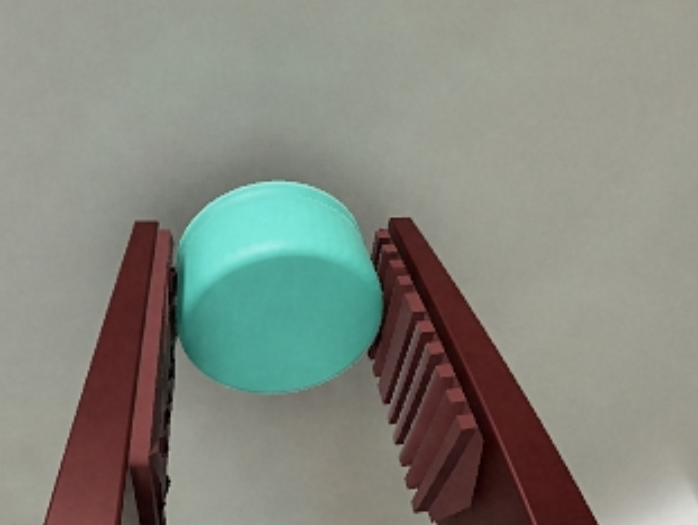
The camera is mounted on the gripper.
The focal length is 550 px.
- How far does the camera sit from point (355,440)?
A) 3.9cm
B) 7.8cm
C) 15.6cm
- C
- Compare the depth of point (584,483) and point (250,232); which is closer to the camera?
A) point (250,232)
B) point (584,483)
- A
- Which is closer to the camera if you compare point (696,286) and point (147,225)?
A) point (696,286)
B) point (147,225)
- B
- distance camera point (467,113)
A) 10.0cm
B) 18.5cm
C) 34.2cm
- A
